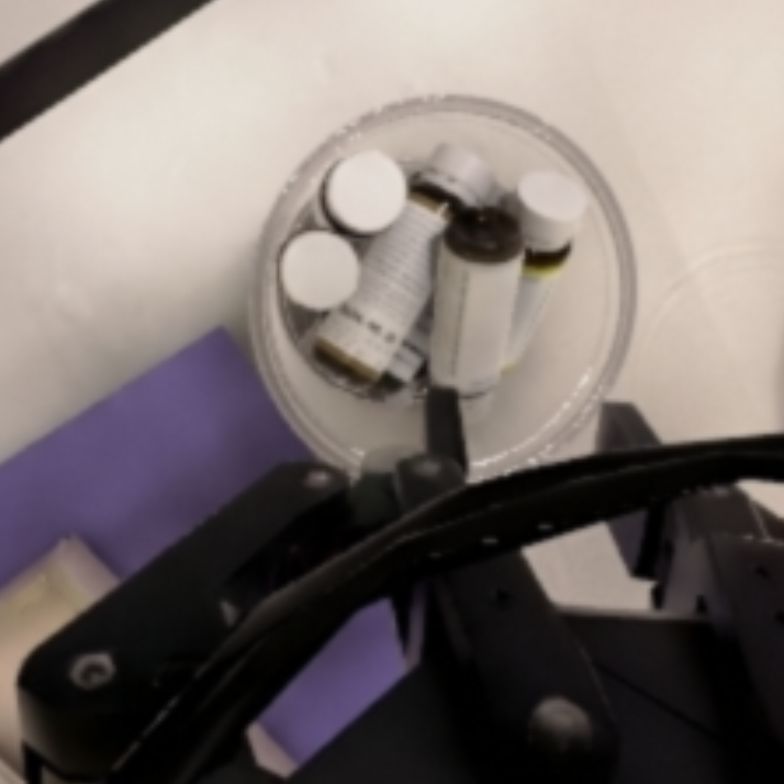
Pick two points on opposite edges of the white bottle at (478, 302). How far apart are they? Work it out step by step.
Actual size ≈ 2.3 cm
Opposite edges: (434, 297), (513, 307)
Size in pixels = √((513 − 434)² + (307 − 297)²) = 80 px
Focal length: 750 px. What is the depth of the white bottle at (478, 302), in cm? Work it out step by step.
Distance = focal length × actual size ÷ size in pixels = 750 × 2.3 ÷ 80 = 21.6 cm
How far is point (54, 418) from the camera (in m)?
0.269
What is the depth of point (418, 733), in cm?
7.6
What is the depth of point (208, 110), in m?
0.263
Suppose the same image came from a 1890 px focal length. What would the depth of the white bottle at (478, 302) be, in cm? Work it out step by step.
Distance = focal length × actual size ÷ size in pixels = 1890 × 2.3 ÷ 80 = 54.3 cm
